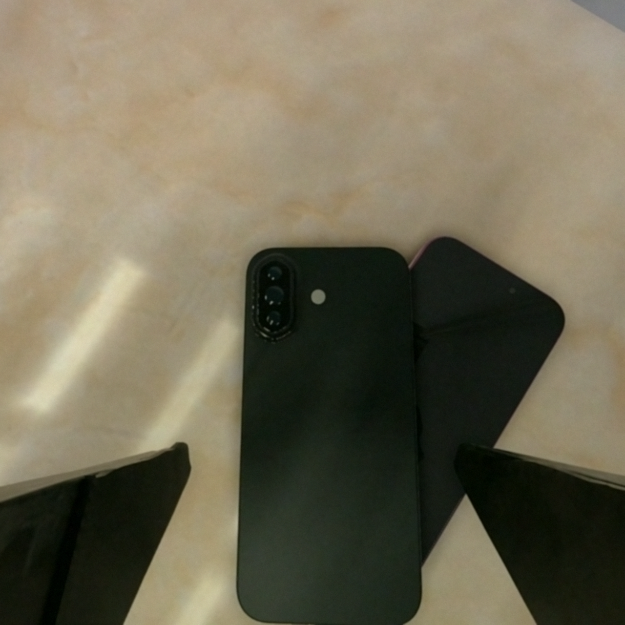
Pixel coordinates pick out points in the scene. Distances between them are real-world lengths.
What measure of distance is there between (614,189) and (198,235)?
211mm

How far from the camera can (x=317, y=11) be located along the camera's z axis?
5.65 inches

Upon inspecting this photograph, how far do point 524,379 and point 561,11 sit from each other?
0.648 feet

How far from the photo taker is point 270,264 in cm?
11.6

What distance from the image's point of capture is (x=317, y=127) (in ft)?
0.454

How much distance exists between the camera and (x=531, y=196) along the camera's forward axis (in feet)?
0.456

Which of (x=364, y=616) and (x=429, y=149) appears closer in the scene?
(x=364, y=616)

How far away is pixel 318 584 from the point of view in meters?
0.104

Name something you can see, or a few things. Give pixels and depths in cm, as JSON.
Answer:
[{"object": "dark flat slab", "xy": [335, 500], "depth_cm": 10.7}]

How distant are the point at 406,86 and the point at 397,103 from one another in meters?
0.011

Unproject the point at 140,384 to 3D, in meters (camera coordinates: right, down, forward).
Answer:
(-0.079, 0.033, 0.126)

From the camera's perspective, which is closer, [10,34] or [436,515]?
[436,515]

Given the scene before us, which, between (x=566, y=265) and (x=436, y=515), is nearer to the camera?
(x=436, y=515)

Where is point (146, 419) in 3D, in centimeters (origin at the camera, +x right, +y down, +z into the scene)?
(-7.5, 4.8, 12.5)

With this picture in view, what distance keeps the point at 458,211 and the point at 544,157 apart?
54 mm

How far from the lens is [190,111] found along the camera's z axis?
13.7 cm

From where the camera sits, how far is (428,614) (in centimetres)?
12.2

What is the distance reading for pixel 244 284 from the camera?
131 millimetres
